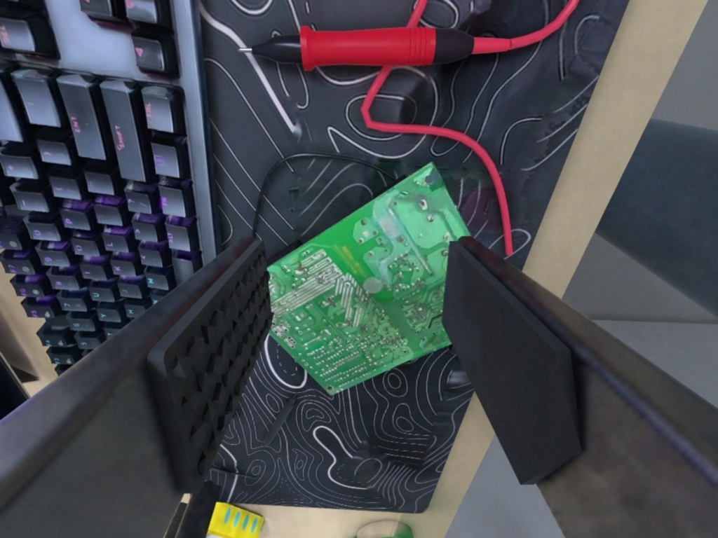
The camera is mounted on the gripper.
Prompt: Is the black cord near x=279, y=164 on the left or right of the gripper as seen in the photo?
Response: It's left for the black cord near x=279, y=164.

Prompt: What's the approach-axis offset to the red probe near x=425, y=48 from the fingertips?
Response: 112 mm in the pointing direction.

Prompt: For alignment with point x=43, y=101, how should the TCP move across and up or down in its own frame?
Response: In the gripper's frame, pointing the fingers straight at point x=43, y=101 calls for a shift of 156 mm left and 54 mm up.

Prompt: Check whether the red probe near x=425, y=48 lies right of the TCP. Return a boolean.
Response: true

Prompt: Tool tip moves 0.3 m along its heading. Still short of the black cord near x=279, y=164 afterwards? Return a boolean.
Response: false

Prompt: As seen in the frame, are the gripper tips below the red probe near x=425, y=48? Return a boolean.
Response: True.

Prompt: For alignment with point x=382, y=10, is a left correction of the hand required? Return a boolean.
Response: false

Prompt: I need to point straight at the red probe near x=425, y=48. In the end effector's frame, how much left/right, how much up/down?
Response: Move the gripper 36 mm right and 79 mm up.

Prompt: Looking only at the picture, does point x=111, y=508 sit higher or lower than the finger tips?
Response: Point x=111, y=508 is lower in the picture.

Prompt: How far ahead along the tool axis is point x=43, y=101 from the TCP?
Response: Something like 107 mm.

